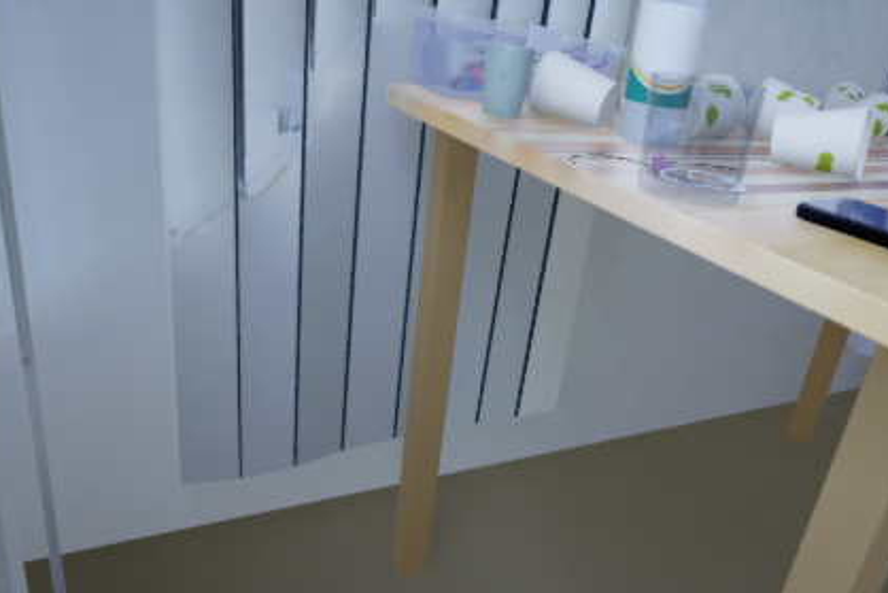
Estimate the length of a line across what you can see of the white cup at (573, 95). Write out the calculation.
Physical size ~ 6.1 cm
Opposite edges: (567, 121), (582, 63)
Size in pixels = sqrt((582 - 567)**2 + (121 - 63)**2) = 60 px
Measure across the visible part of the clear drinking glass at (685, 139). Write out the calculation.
Physical size ~ 7.4 cm
Opposite edges: (644, 134), (751, 147)
Size in pixels = sqrt((751 - 644)**2 + (147 - 134)**2) = 108 px
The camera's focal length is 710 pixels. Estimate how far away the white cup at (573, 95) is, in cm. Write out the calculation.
Depth = focal length * physical size / size in pixels = 710 * 6.1 / 60 = 72.2 cm
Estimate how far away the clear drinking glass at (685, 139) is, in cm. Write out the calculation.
Depth = focal length * physical size / size in pixels = 710 * 7.4 / 108 = 48.6 cm
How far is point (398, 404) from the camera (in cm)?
110.2
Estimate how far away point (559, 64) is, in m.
0.756
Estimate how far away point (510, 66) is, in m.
0.707
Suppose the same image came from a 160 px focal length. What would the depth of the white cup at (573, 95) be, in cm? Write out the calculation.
Depth = focal length * physical size / size in pixels = 160 * 6.1 / 60 = 16.3 cm
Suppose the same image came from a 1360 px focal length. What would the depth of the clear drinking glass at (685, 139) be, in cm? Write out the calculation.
Depth = focal length * physical size / size in pixels = 1360 * 7.4 / 108 = 93.2 cm
